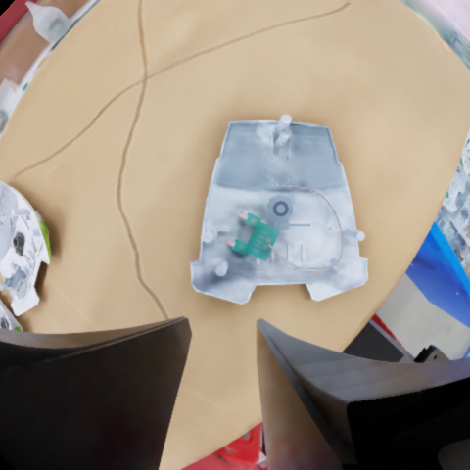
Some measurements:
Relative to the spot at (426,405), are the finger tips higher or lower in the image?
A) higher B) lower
A
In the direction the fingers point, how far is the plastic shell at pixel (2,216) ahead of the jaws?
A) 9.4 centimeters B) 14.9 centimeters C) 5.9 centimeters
C
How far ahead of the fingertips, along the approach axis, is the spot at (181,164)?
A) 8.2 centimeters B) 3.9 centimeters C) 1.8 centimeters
A
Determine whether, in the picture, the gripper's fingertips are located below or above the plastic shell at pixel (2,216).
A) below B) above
A
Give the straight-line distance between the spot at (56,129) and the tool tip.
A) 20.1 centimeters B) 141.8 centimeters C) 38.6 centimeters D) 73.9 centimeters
A
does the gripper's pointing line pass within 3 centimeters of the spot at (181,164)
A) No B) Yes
A
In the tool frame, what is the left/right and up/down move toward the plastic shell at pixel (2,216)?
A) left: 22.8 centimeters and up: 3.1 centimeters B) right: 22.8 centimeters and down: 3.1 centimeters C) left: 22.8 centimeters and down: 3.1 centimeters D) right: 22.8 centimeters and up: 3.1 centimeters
A
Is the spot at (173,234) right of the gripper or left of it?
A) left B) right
A
